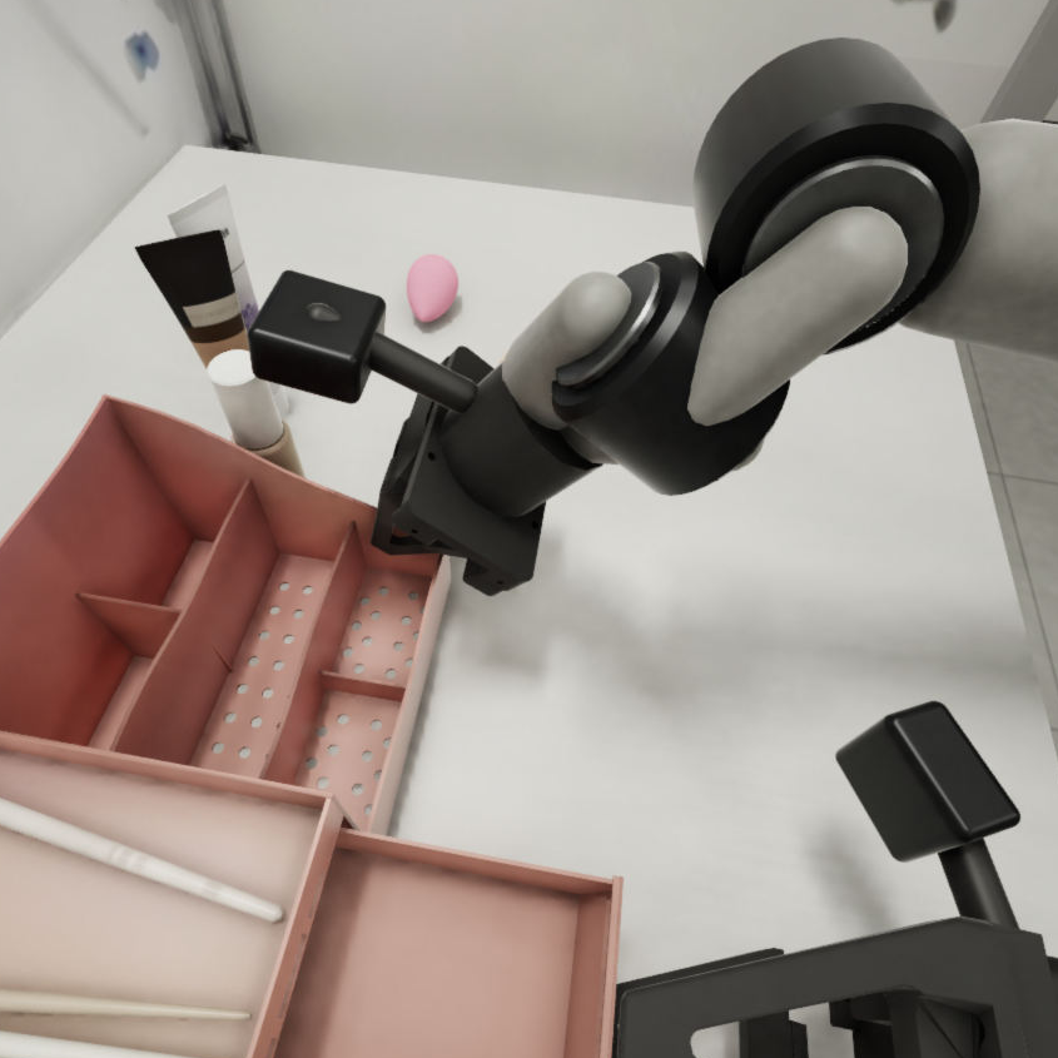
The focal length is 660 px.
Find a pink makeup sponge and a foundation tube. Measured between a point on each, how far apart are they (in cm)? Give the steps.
Pink makeup sponge: at (441, 278), depth ≈ 49.0 cm
Foundation tube: at (197, 302), depth ≈ 34.6 cm
Gap across the image ≈ 14.3 cm
Depth gap = 49.0 − 34.6 = 14.4 cm
Straight-line distance = √(gap across the image² + depth gap²) = √(14.3² + 14.4²) = 20.3 cm
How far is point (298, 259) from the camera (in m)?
0.555
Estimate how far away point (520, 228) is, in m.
0.586
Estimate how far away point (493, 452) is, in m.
0.257
